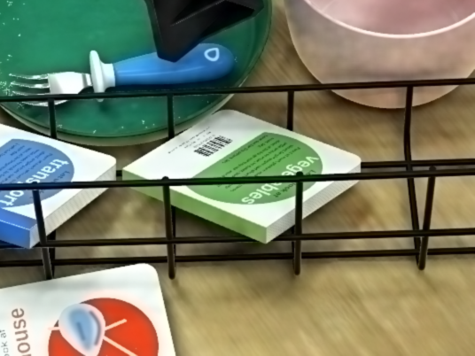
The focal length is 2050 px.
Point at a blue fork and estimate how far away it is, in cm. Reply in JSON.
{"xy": [204, 63], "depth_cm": 118.2}
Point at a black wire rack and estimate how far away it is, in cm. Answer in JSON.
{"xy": [431, 174], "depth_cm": 101.8}
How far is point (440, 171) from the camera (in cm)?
101.8
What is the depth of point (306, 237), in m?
1.067
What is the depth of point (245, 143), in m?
1.136
